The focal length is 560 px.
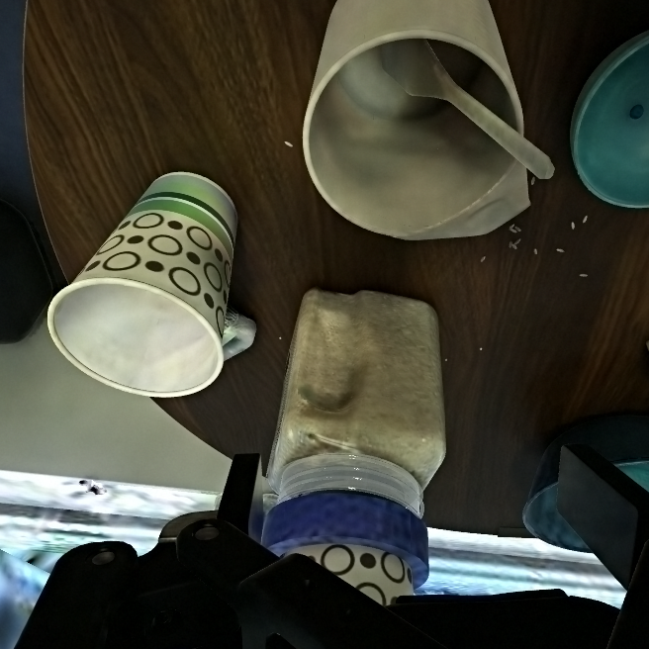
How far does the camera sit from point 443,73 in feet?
0.74

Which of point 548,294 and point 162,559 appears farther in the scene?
point 548,294

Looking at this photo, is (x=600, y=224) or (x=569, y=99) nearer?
(x=569, y=99)

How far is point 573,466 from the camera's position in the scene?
14.8cm

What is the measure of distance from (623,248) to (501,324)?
95 mm

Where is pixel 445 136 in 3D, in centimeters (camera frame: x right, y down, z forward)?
(5.9, -9.1, 27.4)

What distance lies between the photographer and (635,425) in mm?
441

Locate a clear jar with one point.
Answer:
(335, 355)

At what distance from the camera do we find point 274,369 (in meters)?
0.47

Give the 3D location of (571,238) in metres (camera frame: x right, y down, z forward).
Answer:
(0.154, -0.053, 0.348)

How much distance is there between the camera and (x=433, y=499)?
611 mm

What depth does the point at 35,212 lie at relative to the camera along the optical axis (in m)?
1.27

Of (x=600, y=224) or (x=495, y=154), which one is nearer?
(x=495, y=154)

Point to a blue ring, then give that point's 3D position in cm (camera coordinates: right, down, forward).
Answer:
(324,520), at (0.0, 10.2, 28.8)

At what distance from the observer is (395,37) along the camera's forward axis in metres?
0.18

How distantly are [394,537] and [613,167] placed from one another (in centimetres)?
22.3

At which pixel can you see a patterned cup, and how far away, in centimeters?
(168, 240), 28.4 centimeters

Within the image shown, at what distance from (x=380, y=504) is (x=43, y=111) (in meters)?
0.29

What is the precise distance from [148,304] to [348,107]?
0.17m

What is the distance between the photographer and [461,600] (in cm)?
9.3

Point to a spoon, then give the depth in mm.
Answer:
[412, 63], 249 mm
